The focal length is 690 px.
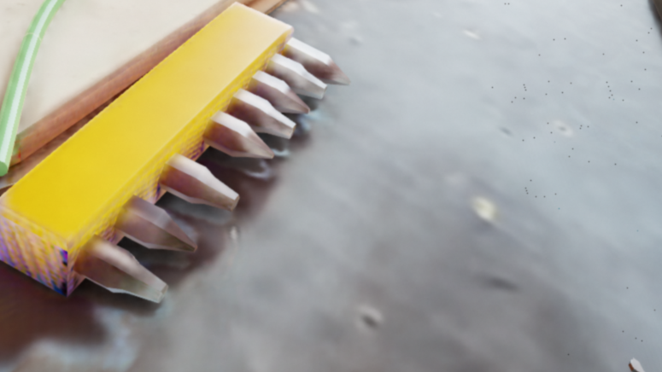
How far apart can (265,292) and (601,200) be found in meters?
0.083

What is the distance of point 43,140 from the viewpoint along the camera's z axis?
0.383ft

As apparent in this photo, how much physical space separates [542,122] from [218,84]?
0.278 ft

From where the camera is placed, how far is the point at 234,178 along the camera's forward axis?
0.127m

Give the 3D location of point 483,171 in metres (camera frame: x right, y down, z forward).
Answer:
(0.033, -0.003, 0.149)

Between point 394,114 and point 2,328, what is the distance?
0.094 meters

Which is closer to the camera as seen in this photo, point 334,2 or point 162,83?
point 162,83

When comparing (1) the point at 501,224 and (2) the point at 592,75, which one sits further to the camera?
(2) the point at 592,75

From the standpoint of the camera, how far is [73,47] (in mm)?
132

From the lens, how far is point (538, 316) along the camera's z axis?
12.2 centimetres

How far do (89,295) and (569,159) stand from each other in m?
0.112

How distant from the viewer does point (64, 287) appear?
0.320 ft

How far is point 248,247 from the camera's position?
0.380 feet

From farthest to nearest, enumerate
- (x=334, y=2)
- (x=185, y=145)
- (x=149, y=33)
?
(x=334, y=2)
(x=149, y=33)
(x=185, y=145)

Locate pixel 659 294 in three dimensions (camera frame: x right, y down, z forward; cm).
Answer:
(6.3, 2.1, 13.5)

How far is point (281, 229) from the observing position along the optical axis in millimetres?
121

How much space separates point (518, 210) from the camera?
0.468 feet
